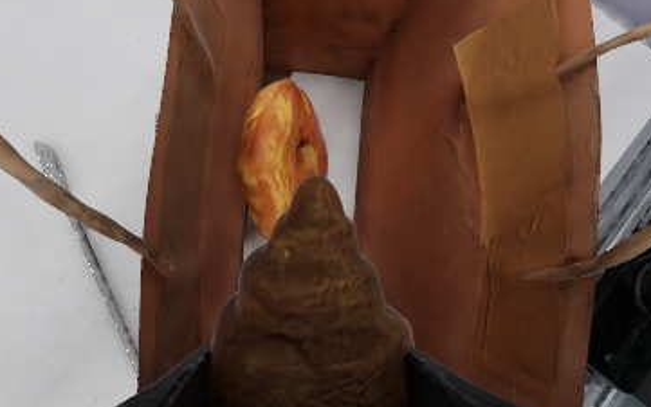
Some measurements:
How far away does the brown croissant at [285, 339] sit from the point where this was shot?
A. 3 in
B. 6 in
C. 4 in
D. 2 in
C. 4 in
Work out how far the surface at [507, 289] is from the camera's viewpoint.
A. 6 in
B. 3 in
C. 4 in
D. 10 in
A. 6 in
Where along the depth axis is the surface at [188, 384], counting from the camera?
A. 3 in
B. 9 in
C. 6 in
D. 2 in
A. 3 in
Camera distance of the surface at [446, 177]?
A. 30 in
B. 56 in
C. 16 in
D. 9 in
D. 9 in
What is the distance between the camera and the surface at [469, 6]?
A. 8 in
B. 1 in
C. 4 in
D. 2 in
A. 8 in
